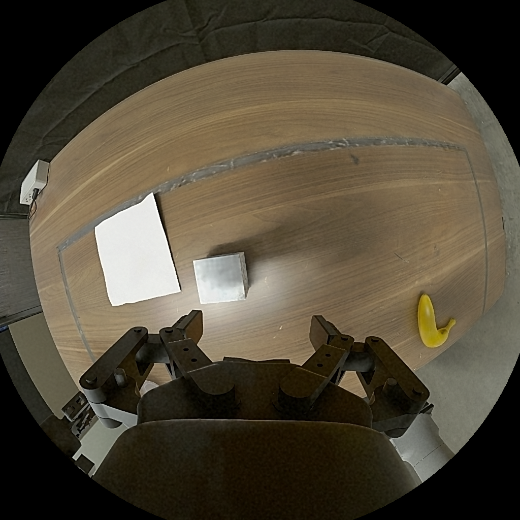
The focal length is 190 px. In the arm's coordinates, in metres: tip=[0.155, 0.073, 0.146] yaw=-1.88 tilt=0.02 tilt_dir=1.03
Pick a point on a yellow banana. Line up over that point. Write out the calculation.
Yellow banana: pixel (430, 328)
Where the gripper would land: (259, 289)
Error right in the image ≈ 0.309 m
Error up in the image ≈ -0.064 m
Image right, in the arm's axes = (cos(yaw), sin(yaw)) = (cos(-1.88), sin(-1.88)) = (-0.304, -0.953)
Image up, in the arm's axes = (-sin(yaw), cos(yaw)) = (0.953, -0.304)
Move = error right × image right + error up × image up = 0.309 × (-0.304, -0.953) + (-0.064) × (0.953, -0.304) = (-0.155, -0.275) m
New position = tip + move = (0.155, 0.073) + (-0.155, -0.275) = (0.000, -0.202) m
Length of the move = √((-0.155)² + (-0.275)²) = 0.316 m
Already lined up (within 0.02 m)? 0.316 ≥ 0.02, so no
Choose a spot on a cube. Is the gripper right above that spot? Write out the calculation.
Cube: pixel (220, 274)
Where the gripper would land: (259, 289)
Error right in the image ≈ -0.044 m
Error up in the image ≈ 0.027 m
Image right, in the arm's axes = (cos(yaw), sin(yaw)) = (cos(-1.88), sin(-1.88)) = (-0.304, -0.953)
Image up, in the arm's axes = (-sin(yaw), cos(yaw)) = (0.953, -0.304)
Move = error right × image right + error up × image up = -0.044 × (-0.304, -0.953) + 0.027 × (0.953, -0.304) = (0.039, 0.034) m
New position = tip + move = (0.155, 0.073) + (0.039, 0.034) = (0.194, 0.107) m
Length of the move = √(0.039² + 0.034²) = 0.052 m
Lined up (within 0.02 m)? 0.052 ≥ 0.02, so no
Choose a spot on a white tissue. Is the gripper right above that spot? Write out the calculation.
White tissue: pixel (122, 242)
Where the gripper would land: (259, 289)
Error right in the image ≈ -0.226 m
Error up in the image ≈ 0.058 m
Image right, in the arm's axes = (cos(yaw), sin(yaw)) = (cos(-1.88), sin(-1.88)) = (-0.304, -0.953)
Image up, in the arm's axes = (-sin(yaw), cos(yaw)) = (0.953, -0.304)
Move = error right × image right + error up × image up = -0.226 × (-0.304, -0.953) + 0.058 × (0.953, -0.304) = (0.124, 0.198) m
New position = tip + move = (0.155, 0.073) + (0.124, 0.198) = (0.279, 0.271) m
Length of the move = √(0.124² + 0.198²) = 0.234 m
Lined up (within 0.02 m)? 0.234 ≥ 0.02, so no
